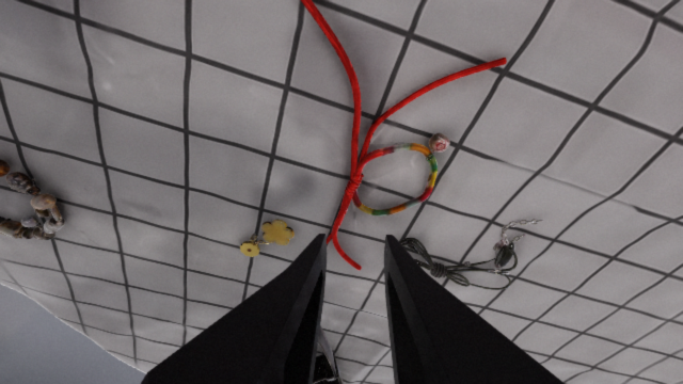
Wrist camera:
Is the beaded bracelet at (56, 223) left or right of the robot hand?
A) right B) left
B)
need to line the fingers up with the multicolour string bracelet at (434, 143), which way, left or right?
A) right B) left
A)
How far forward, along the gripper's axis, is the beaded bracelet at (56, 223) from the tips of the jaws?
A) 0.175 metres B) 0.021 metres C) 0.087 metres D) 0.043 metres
D)
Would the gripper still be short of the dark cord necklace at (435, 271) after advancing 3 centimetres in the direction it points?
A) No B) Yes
B)
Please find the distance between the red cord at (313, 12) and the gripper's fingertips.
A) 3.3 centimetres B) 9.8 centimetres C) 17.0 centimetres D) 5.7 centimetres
B)
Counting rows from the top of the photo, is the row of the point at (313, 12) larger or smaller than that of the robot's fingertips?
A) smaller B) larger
A)
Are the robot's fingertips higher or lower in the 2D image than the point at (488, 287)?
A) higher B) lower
A)
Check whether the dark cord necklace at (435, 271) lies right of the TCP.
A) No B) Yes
B)
